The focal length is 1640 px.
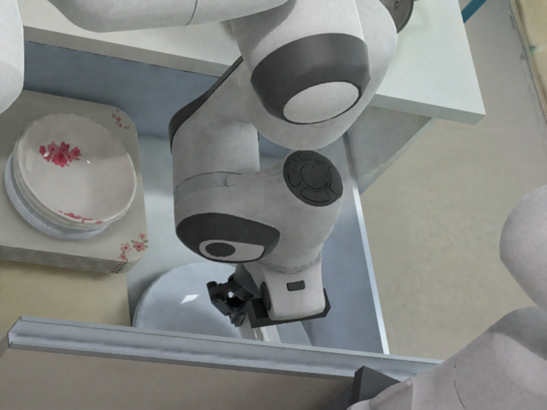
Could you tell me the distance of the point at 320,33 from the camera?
137.2 cm

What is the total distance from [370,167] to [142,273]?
0.334 m

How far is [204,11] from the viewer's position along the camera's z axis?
130.7 centimetres

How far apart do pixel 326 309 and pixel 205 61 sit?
0.313m

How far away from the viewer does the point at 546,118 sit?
3.484m

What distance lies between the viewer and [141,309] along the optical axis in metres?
2.084

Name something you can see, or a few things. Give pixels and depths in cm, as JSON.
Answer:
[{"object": "white bowl", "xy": [77, 179], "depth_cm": 209.0}]

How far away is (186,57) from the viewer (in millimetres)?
1831

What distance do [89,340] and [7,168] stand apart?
43.4 cm

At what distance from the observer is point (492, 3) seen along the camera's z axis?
3605 millimetres

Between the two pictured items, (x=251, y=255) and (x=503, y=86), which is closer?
(x=251, y=255)

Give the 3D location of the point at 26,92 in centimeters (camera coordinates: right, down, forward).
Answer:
(-32.1, -14.7, 213.5)

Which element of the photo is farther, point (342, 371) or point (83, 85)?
point (83, 85)

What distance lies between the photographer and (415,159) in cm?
323.4

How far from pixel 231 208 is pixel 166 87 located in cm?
49.4

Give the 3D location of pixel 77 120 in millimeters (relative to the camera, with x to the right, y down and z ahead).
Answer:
(-249, -107, 2088)

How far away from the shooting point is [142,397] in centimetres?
178.5

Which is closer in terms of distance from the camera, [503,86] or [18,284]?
[18,284]
